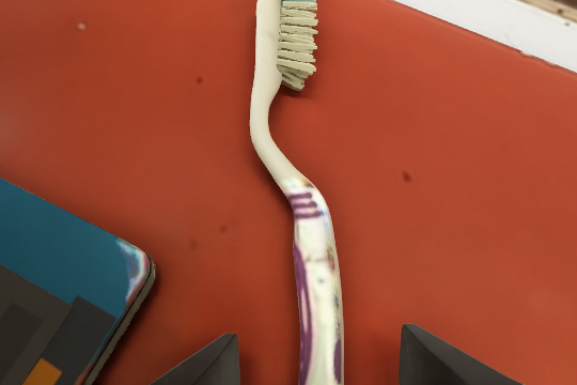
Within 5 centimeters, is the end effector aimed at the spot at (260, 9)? No.
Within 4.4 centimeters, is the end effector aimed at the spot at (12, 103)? No.
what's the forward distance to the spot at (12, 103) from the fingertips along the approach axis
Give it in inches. 1.9 inches.
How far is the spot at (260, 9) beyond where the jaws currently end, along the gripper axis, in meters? 0.051 meters.
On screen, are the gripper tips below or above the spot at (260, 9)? Below.
